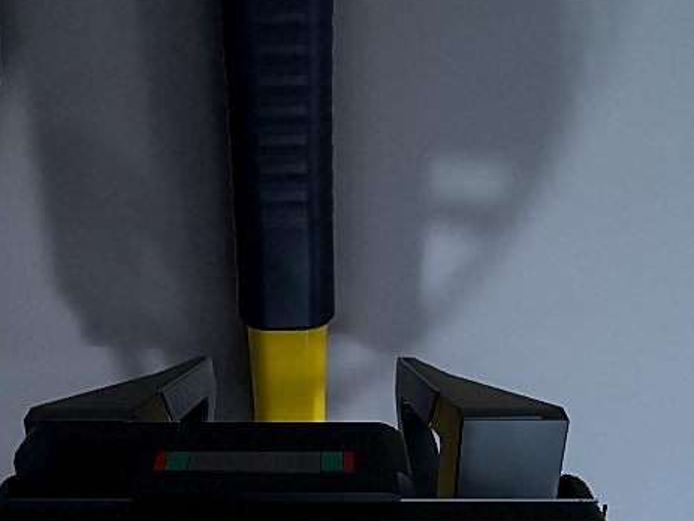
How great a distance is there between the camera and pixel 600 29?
0.190m

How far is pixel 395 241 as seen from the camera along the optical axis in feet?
0.688

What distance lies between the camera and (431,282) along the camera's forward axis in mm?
215

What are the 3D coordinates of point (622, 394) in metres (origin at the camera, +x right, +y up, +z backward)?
(0.091, -0.044, -0.232)

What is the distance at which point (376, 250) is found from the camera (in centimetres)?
21.0

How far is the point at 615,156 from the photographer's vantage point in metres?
0.203

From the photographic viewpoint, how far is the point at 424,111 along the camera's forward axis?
0.196 meters

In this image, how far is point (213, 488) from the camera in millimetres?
110

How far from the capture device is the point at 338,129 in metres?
0.197

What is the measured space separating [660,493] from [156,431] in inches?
7.74

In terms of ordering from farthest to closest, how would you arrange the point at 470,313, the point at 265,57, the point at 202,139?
the point at 470,313
the point at 202,139
the point at 265,57

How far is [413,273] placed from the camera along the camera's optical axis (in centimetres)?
21.3

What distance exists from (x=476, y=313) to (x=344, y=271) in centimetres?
4.4

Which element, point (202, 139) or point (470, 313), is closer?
point (202, 139)

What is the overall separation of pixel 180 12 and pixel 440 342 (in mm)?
123

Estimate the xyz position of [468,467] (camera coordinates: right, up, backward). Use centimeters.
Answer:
(2.3, -4.0, -13.4)

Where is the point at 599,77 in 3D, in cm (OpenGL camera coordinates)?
(6.9, 5.0, -19.5)

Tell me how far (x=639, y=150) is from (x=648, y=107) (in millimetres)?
12

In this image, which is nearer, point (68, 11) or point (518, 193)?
point (68, 11)

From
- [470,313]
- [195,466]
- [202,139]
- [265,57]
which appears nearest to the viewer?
[195,466]

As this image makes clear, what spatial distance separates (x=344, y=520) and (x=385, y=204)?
0.114m

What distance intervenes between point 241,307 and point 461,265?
0.068 metres
